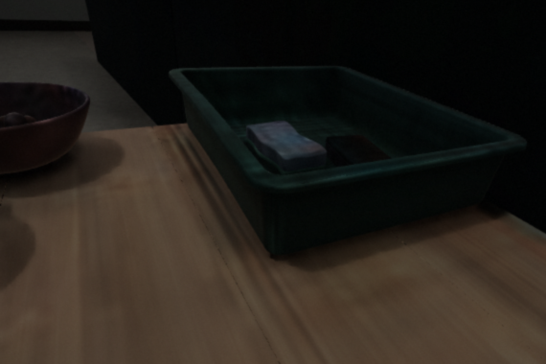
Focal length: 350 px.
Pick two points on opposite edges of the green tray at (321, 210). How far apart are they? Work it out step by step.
Physical size ≈ 28.0 cm
Edges: (212, 162), (503, 157)
Size in the image = √((503 − 212)² + (162 − 157)²) = 291 px
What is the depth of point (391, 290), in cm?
26.1
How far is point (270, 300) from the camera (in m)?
0.244
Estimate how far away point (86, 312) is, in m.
0.223
